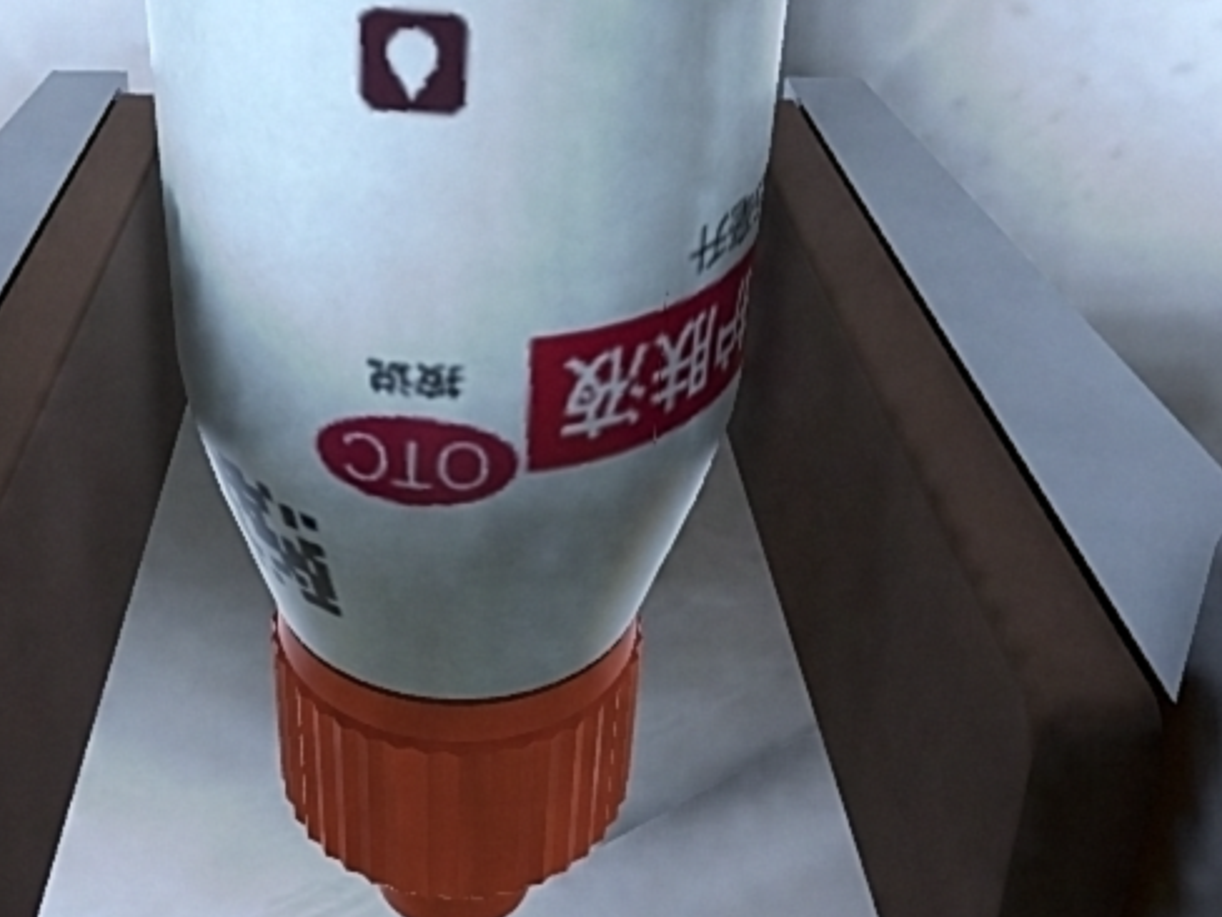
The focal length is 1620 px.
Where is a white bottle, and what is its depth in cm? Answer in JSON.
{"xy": [502, 169], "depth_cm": 6.0}
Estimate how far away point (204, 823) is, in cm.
15.2
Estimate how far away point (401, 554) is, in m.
0.071
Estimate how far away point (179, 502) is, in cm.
13.3
